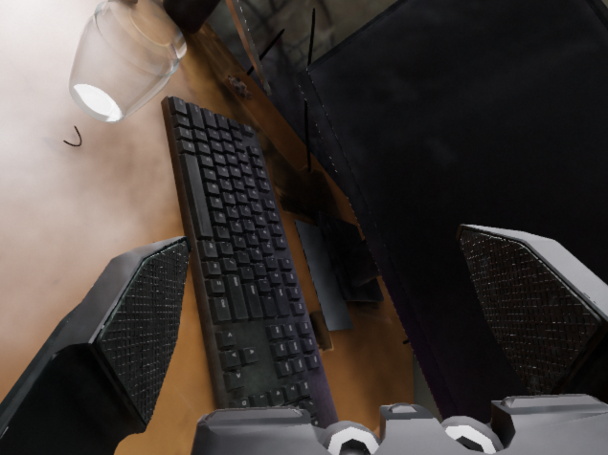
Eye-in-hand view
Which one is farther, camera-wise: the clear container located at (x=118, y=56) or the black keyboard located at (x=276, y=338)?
the black keyboard
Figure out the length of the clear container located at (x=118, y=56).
~4.6 in
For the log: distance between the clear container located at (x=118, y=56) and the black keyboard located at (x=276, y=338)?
~11.1 in
